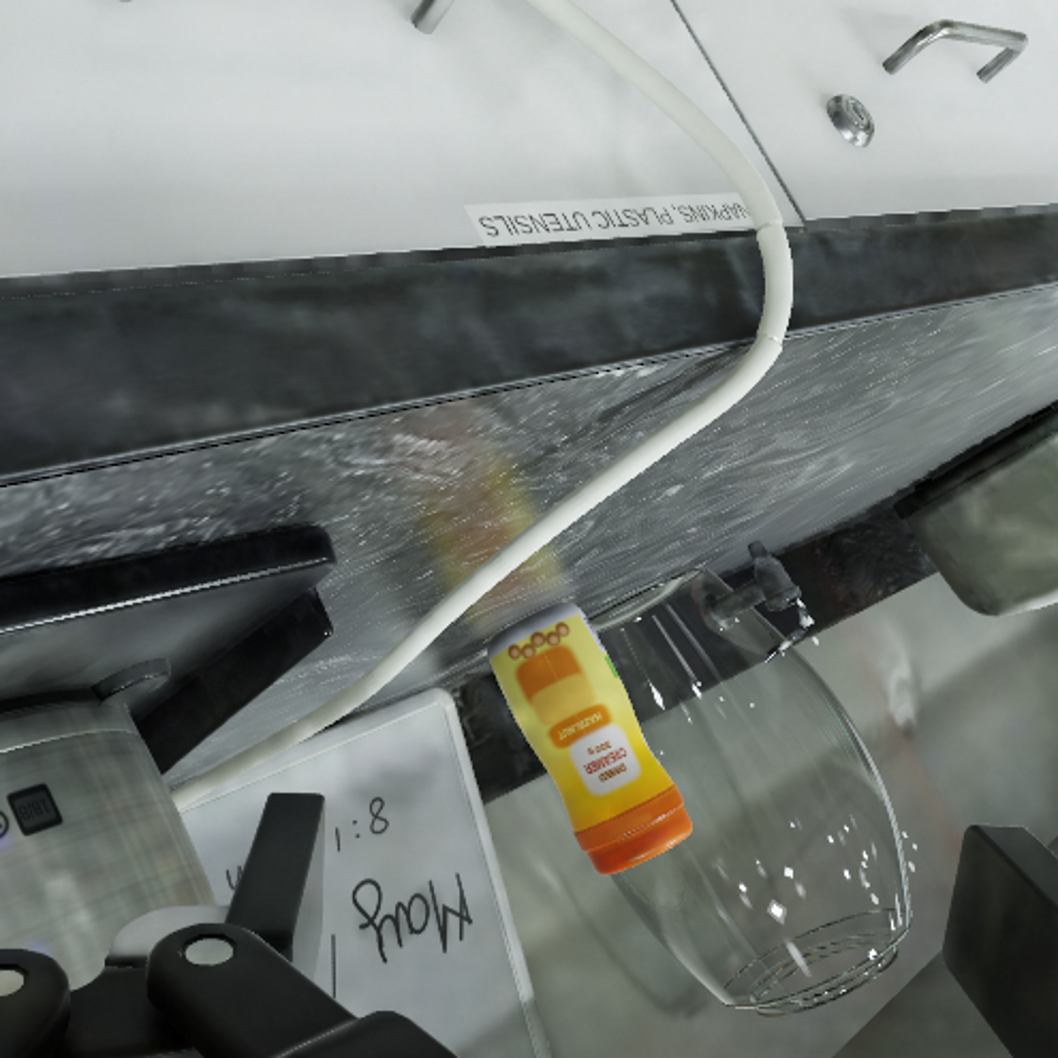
Prompt: What is the distance between the camera and the coffee creamer bottle near (x=586, y=719)? No need to be exact. Say it as you would aloud.
Response: Seventy-four centimetres.

Prompt: What's the physical length of the coffee creamer bottle near (x=586, y=719)? No need to be exact. Say it as you would aloud.
Response: Fourteen centimetres.

Prompt: The coffee creamer bottle near (x=586, y=719) width? No need to be exact. Say it as you would aloud.
Response: Seven centimetres.

Prompt: distance from camera to the clear container near (x=798, y=894)? No need to be exact. Say it as you would aloud.
Response: Eighty-seven centimetres.

